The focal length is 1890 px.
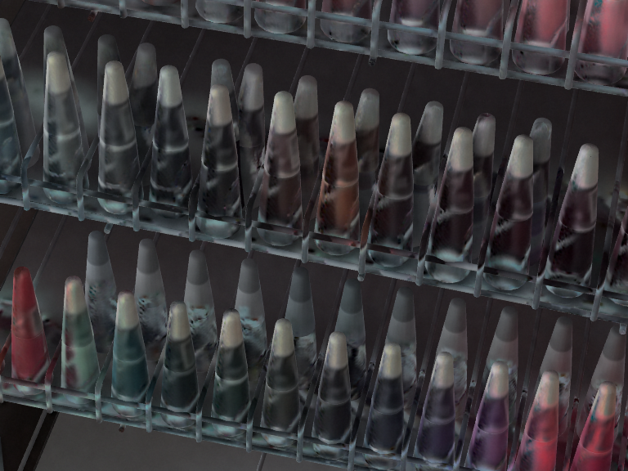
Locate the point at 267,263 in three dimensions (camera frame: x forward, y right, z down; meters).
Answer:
(1.162, -0.028, 0.017)

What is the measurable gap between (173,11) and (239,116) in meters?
0.089

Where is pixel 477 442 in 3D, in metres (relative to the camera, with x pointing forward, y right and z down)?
(1.020, 0.089, 0.112)

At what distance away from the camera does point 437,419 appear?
1012 mm

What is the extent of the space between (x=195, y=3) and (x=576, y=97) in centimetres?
24.4

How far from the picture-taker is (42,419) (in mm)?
1297

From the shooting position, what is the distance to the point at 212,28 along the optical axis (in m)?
0.851

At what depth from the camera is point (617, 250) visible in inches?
35.86

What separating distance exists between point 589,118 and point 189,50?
22.6cm

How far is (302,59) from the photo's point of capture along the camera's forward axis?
3.321 feet

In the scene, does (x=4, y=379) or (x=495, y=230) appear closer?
(x=495, y=230)

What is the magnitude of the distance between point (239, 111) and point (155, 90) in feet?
0.149

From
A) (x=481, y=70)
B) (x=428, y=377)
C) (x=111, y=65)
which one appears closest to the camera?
(x=481, y=70)

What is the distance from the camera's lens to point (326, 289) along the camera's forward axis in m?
1.148

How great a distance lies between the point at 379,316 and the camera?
44.60 inches

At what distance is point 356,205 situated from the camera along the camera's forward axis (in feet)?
3.047

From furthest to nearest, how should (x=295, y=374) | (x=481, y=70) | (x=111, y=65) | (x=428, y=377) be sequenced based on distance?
1. (x=428, y=377)
2. (x=295, y=374)
3. (x=111, y=65)
4. (x=481, y=70)

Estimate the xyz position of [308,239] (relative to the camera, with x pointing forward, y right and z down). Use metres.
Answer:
(0.934, -0.003, 0.002)

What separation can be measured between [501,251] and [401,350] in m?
0.148

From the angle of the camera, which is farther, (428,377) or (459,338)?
(428,377)

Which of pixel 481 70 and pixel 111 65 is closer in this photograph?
pixel 481 70

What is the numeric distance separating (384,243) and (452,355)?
0.133m

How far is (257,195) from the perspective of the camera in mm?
965
